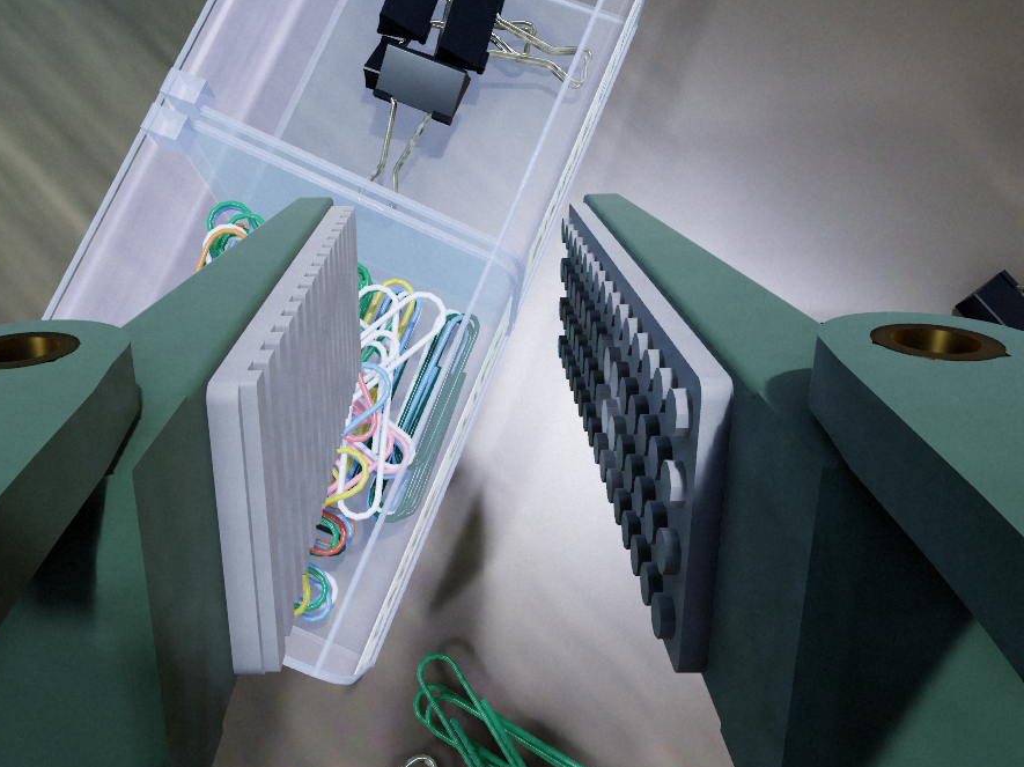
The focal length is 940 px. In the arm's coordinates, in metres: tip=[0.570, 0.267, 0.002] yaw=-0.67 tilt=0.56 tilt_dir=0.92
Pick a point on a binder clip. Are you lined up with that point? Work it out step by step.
Binder clip: at (414, 7)
Going straight down, the gripper lands at: (461, 369)
Error right in the image ~ -0.010 m
Error up in the image ~ 0.094 m
Image right, in the arm's axes = (cos(yaw), sin(yaw)) = (cos(-0.67), sin(-0.67)) = (0.784, -0.621)
Image up, in the arm's axes = (-sin(yaw), cos(yaw)) = (0.621, 0.784)
Move = error right * image right + error up * image up = -0.010 * (0.784, -0.621) + 0.094 * (0.621, 0.784) = (0.051, 0.080) m
Goal = tip + move = (0.570, 0.267) + (0.051, 0.080) = (0.621, 0.347) m
Length of the move = sqrt(0.051**2 + 0.080**2) = 0.095 m
Lined up (within 0.02 m)? 0.095 >= 0.02, so no
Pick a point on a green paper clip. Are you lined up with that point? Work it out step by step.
Green paper clip: at (433, 703)
Going straight down, the gripper lands at: (461, 369)
Error right in the image ~ -0.007 m
Error up in the image ~ -0.062 m
Image right, in the arm's axes = (cos(yaw), sin(yaw)) = (cos(-0.67), sin(-0.67)) = (0.784, -0.621)
Image up, in the arm's axes = (-sin(yaw), cos(yaw)) = (0.621, 0.784)
Move = error right * image right + error up * image up = -0.007 * (0.784, -0.621) + (-0.062) * (0.621, 0.784) = (-0.044, -0.044) m
Goal = tip + move = (0.570, 0.267) + (-0.044, -0.044) = (0.526, 0.223) m
Length of the move = sqrt((-0.044)**2 + (-0.044)**2) = 0.062 m
Lined up (within 0.02 m)? 0.062 >= 0.02, so no
